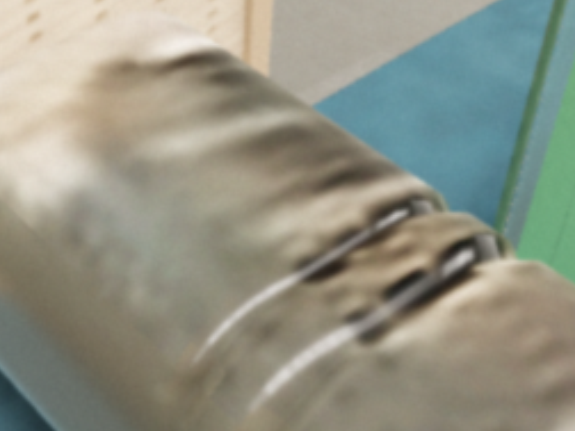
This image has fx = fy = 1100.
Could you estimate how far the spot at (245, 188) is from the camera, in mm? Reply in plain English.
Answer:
I'd estimate 136 millimeters.
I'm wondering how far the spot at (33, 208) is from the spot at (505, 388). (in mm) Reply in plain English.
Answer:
Around 62 millimeters, point to point.
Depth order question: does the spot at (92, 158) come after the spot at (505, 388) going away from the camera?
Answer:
yes
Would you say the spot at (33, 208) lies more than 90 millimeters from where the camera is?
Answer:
yes
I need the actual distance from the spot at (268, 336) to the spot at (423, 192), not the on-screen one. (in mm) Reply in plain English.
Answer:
approx 33 millimeters
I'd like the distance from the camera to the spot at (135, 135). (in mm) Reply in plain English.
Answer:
143 millimeters or so.
